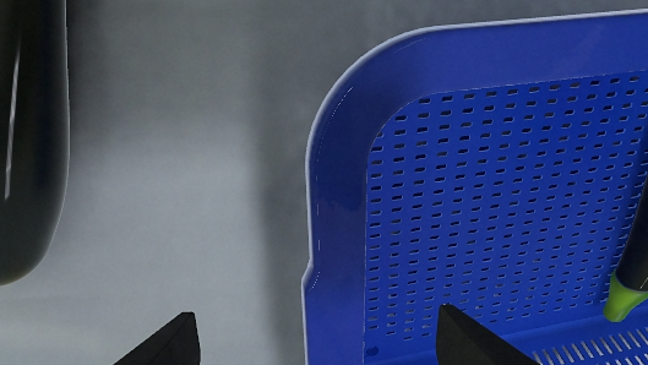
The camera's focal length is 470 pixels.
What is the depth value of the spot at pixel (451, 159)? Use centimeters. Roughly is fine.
26
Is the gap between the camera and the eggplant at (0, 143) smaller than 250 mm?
yes
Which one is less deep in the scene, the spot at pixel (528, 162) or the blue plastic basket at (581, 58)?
blue plastic basket at (581, 58)
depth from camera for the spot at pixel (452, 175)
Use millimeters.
266
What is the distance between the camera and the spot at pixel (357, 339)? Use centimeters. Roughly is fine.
16
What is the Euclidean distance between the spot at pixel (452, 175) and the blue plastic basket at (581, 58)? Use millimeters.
138
